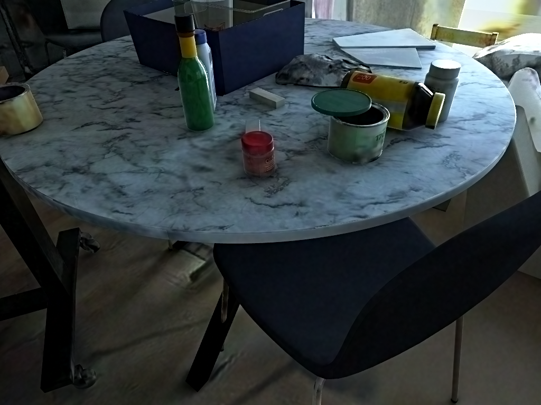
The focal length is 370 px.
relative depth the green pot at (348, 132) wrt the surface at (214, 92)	-180 millimeters
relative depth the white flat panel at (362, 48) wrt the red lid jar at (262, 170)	433 millimeters
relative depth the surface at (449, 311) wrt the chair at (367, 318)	70 millimeters
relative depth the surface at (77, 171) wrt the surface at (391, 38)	-442 millimeters
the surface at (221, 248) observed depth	800 millimeters
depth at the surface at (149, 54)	846 millimeters
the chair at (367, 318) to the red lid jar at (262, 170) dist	237 millimeters
